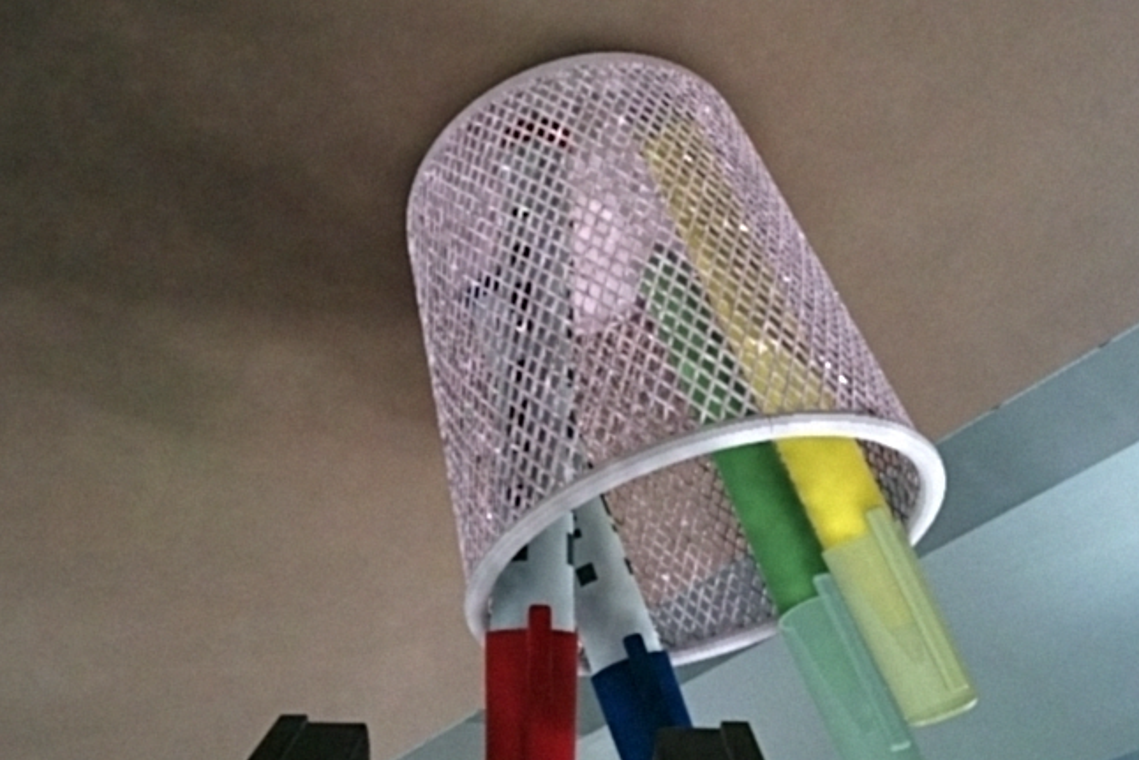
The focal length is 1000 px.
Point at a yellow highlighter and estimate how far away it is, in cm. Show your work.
Position in the image: (852, 543)
Endpoints: (839, 590), (915, 552)
Span in the image = sqrt((915 - 839)^2 + (590 - 552)^2) = 85 px
True span ≈ 1.5 cm
Distance from the camera = focal length * true span / span in the image = 1000 * 1.5 / 85 = 17.6 cm
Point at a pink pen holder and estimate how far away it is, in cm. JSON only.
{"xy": [617, 214], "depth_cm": 17.1}
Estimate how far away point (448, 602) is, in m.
0.386
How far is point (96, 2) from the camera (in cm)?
16.8
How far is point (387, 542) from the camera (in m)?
0.338
